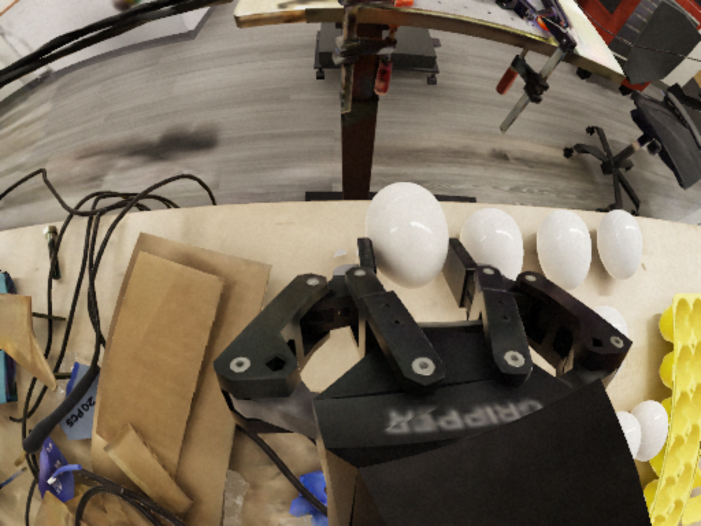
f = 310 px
Tell me how far into the scene the cardboard sheet located at column 166, row 317 sits, measured from the camera.
~17.3 cm.

I want to know how far the white egg located at column 404, row 207 is from the camera.
~15.0 cm.

Pick the farther one: the small cardboard strip located at column 144, row 463 or pixel column 393, row 145.
Pixel column 393, row 145.

What distance is there between the white egg located at column 404, row 207 and the cardboard sheet located at column 166, row 317?
~15.7 cm.

Please identify which of pixel column 325, row 366 and pixel column 245, row 412 is nearest the camera.
Pixel column 245, row 412.

So how far away from us is pixel column 275, row 122 in this picture?
~133.7 cm.

What depth does the camera see pixel column 189, row 280 at?
~18.1 cm.

